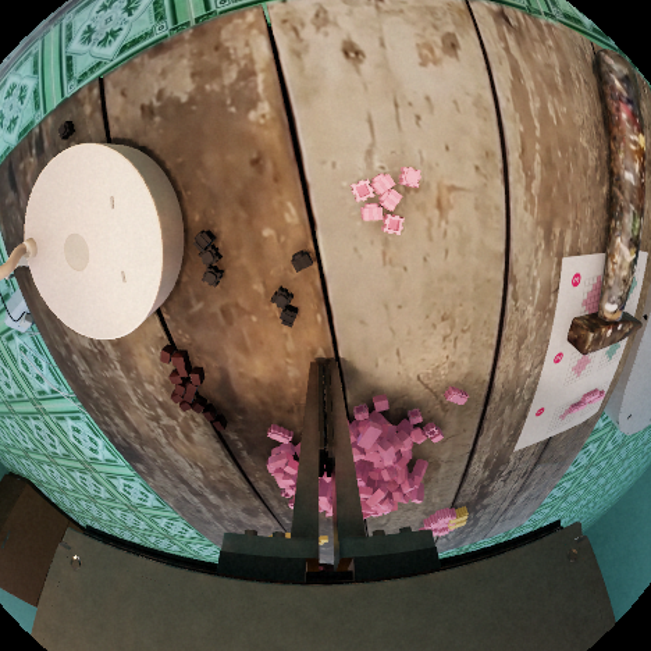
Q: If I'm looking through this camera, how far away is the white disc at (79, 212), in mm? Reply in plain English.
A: About 85 mm.
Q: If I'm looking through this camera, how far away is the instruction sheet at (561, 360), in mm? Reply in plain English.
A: About 158 mm.
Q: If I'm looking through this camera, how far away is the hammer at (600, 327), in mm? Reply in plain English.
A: About 125 mm.
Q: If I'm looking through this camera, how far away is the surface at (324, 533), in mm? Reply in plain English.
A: About 265 mm.
